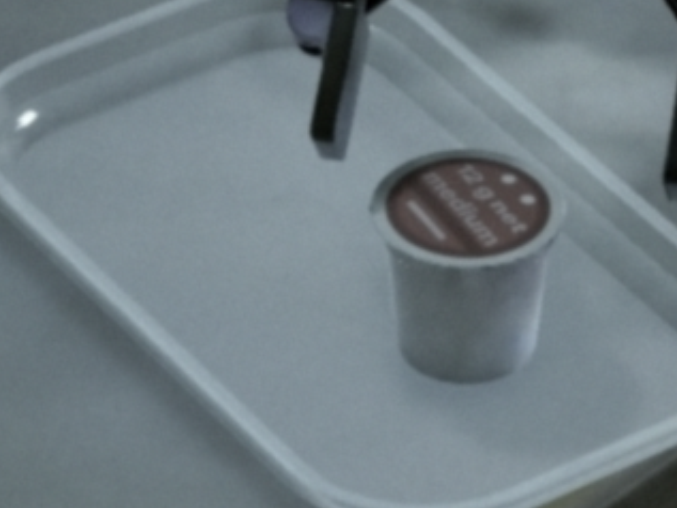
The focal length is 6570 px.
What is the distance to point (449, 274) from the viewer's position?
1.685 meters

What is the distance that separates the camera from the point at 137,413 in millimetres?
1709

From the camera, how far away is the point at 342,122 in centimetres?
169.8

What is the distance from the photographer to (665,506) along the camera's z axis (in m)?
1.700

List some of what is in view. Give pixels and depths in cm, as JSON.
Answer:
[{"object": "white cup", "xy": [453, 210], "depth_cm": 169.8}]

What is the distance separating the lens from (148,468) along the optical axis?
5.548 feet
